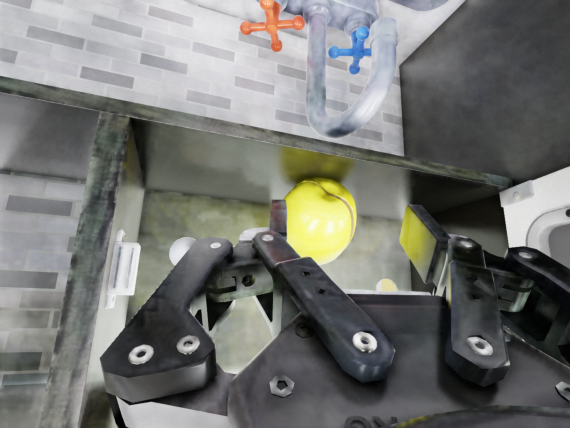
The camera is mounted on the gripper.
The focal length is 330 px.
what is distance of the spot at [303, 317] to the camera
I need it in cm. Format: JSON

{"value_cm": 8.7}

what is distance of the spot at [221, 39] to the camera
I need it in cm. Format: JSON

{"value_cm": 34.6}

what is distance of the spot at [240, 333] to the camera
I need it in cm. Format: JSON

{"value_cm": 28.4}

